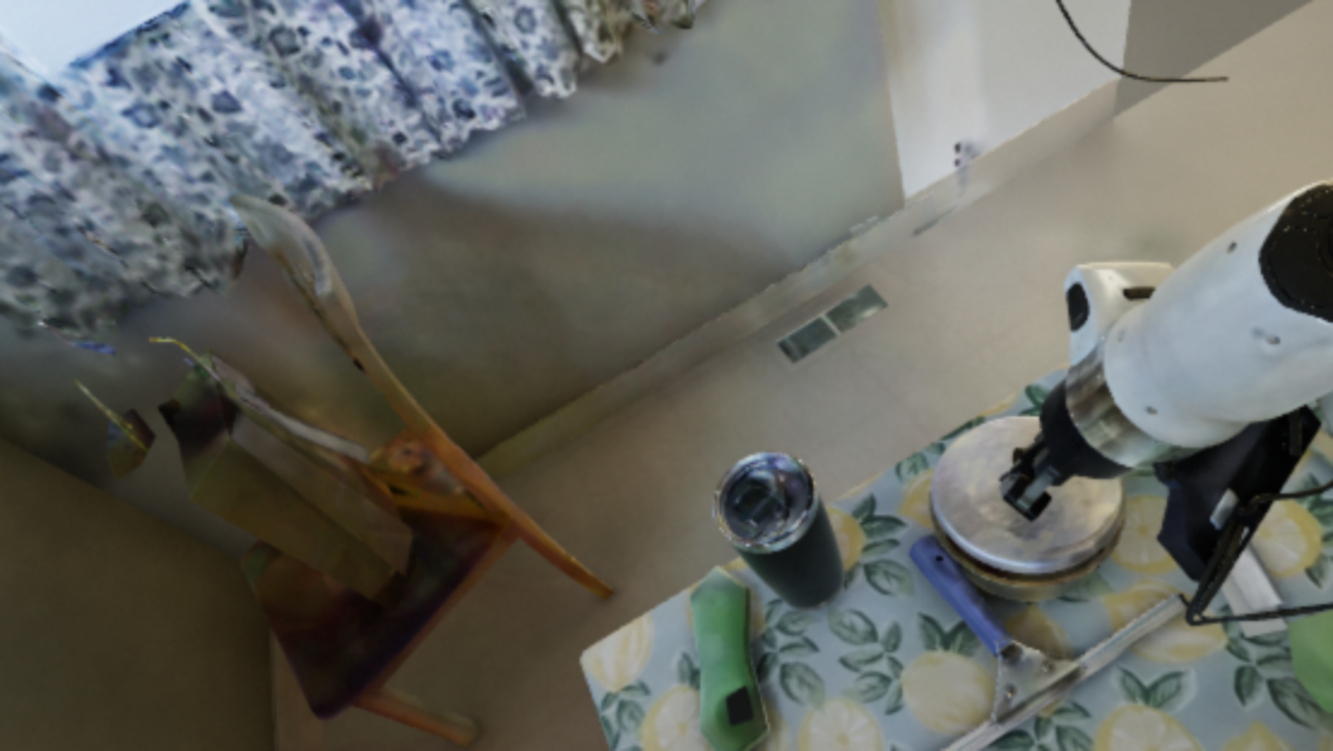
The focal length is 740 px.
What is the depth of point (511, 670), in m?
1.614
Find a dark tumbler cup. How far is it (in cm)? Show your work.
Pixel: (797, 559)
Opposite edges: (760, 578), (834, 532)
Size in the image = sqrt((834 - 760)**2 + (578 - 532)**2) = 87 px
Actual size ~ 7.6 cm
Distance from the camera = focal length * actual size / size in the image = 740 * 7.6 / 87 = 64.6 cm
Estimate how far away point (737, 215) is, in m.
1.727
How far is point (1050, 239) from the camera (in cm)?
189.2
